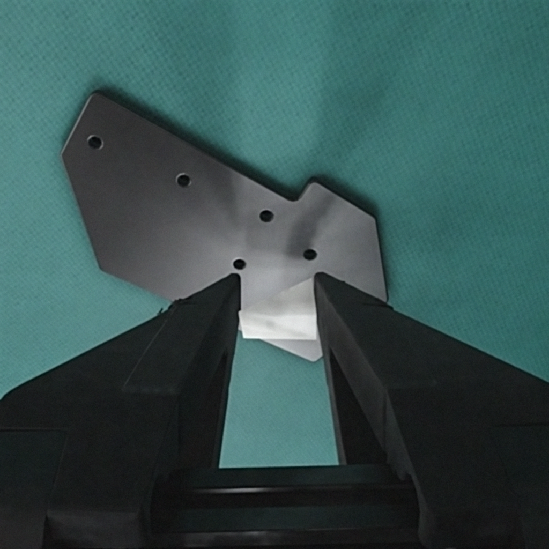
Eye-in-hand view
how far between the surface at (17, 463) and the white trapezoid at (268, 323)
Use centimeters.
9.0 centimetres
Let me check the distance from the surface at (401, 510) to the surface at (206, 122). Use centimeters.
11.0 centimetres
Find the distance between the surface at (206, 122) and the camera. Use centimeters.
15.7 centimetres
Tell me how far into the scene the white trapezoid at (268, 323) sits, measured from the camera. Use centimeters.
15.9 centimetres
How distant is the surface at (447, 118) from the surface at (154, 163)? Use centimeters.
7.6 centimetres
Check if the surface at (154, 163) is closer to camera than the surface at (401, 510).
Nope
